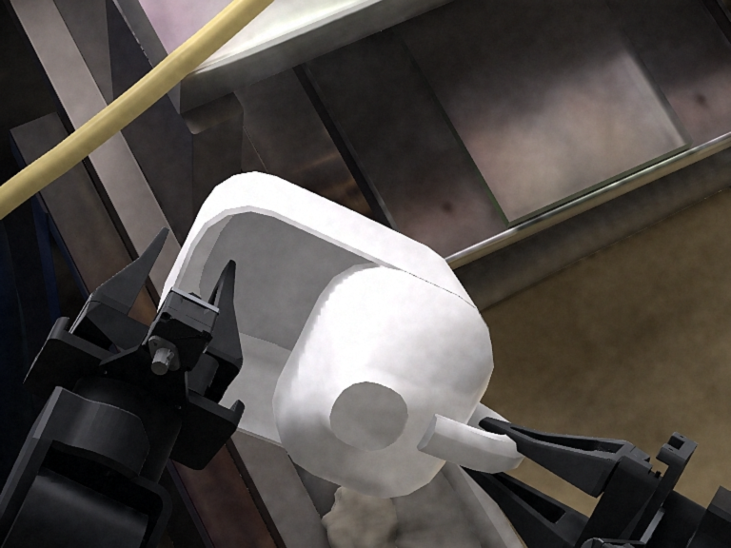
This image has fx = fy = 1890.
what depth is the spot at (521,364) at
=> around 4.7 feet
Estimate how far from the lens the spot at (175,317) is.
=> around 2.8 feet
For this image, determine the depth of the spot at (299,210).
=> around 3.4 feet
Tell me the distance from the camera to the spot at (543,138).
=> around 4.5 feet
Would you say the spot at (598,291) sits under 3.5 feet away from the camera?
=> no
